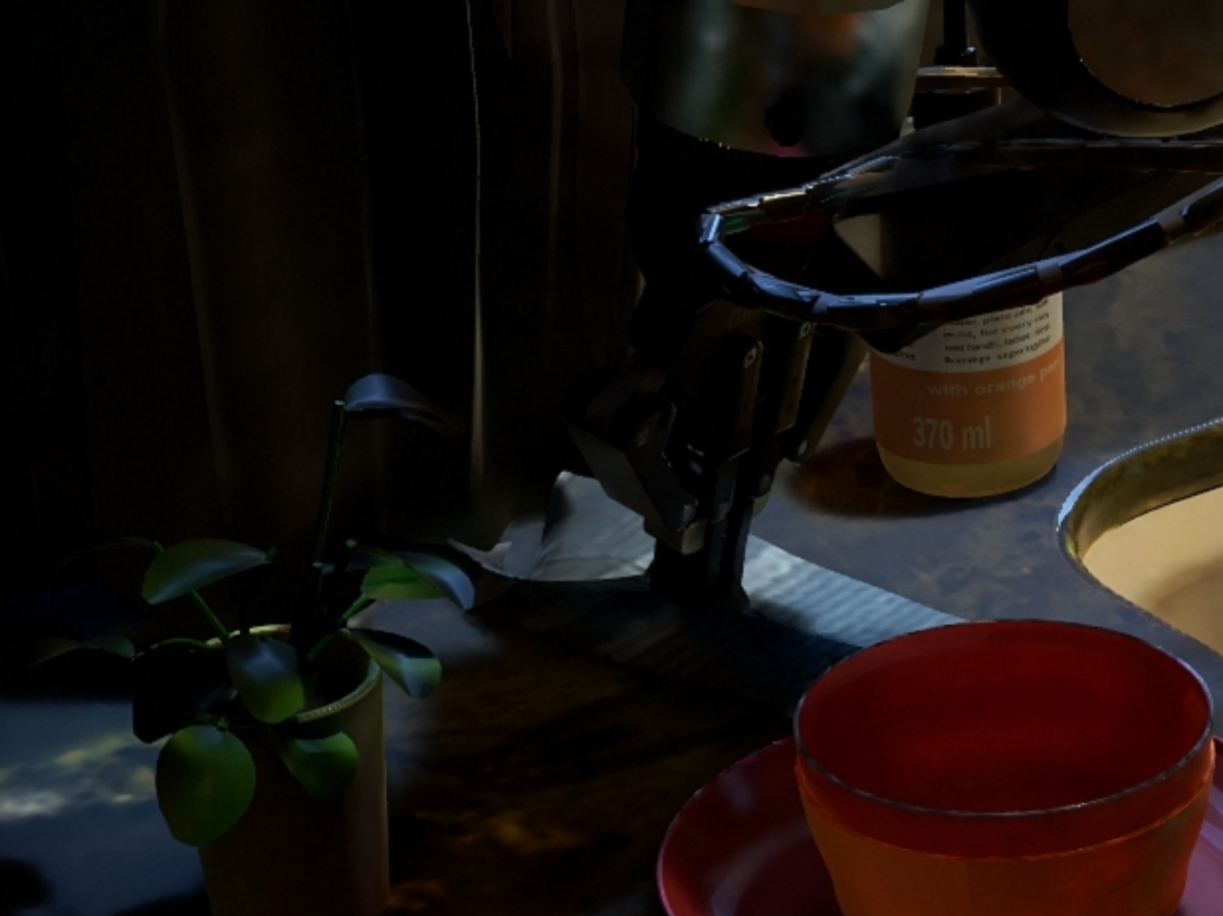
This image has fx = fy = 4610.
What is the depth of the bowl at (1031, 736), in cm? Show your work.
True size ≈ 11.9 cm
Opposite edges: (795, 738), (1211, 738)
Size in the image = 1211 − 795 = 416 px
Distance = focal length × true size / size in the image = 4610 × 11.9 / 416 = 131.9 cm
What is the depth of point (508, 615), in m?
1.523
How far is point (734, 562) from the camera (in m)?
1.453
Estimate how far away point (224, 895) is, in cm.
133.3
